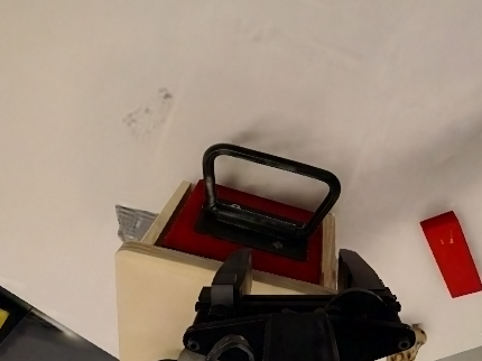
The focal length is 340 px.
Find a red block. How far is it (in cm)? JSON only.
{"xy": [454, 255], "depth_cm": 30.5}
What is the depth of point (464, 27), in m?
0.225
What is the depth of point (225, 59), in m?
0.248
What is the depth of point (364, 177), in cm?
28.9
